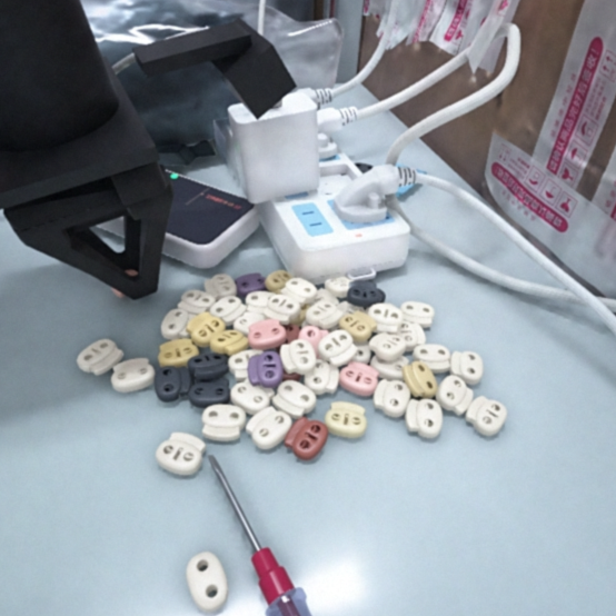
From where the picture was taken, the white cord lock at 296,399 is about nine inches away.
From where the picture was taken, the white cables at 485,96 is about ten inches away.
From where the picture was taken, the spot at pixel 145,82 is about fourteen inches away.
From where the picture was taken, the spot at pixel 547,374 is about ten inches away.
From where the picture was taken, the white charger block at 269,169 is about twelve inches away.
